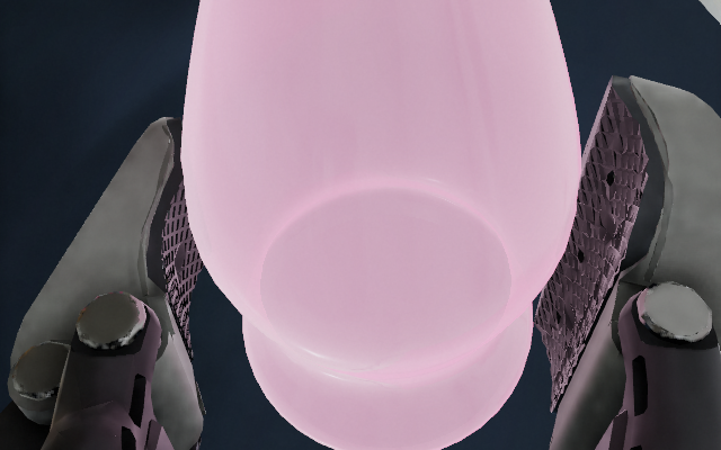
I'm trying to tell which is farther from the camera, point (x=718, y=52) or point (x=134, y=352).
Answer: point (x=718, y=52)
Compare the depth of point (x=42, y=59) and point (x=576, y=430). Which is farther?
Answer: point (x=42, y=59)
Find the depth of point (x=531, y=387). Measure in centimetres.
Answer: 22.0
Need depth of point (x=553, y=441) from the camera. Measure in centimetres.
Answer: 11.3
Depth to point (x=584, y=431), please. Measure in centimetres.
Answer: 9.9
